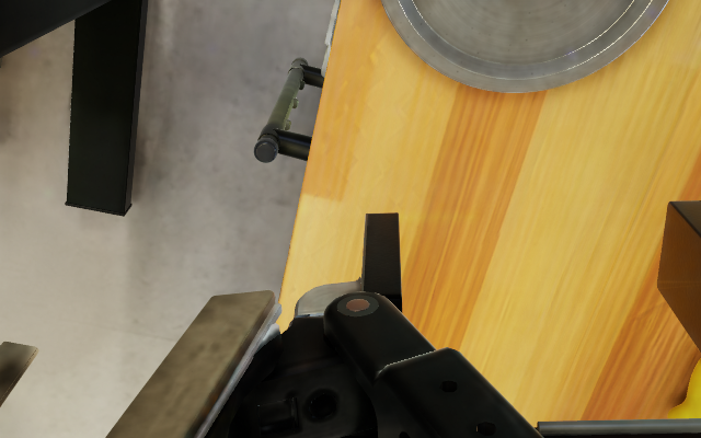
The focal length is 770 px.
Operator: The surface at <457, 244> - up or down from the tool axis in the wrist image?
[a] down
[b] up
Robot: a
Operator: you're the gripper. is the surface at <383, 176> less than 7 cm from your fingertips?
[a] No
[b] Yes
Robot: a
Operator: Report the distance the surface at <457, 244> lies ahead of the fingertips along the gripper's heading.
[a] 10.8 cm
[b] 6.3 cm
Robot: a
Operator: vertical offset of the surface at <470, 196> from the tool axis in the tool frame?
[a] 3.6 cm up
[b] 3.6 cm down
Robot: b
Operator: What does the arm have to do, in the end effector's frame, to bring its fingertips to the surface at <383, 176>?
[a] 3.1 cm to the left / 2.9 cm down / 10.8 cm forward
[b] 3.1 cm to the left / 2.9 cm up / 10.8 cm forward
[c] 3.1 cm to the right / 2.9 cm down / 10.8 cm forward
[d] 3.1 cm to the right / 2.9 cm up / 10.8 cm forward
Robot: a
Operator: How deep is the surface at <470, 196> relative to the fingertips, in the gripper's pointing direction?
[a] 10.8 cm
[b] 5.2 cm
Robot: a
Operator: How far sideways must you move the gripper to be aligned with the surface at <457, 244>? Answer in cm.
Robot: 0.2 cm to the left
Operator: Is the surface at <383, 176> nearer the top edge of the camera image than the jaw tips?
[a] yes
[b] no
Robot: a
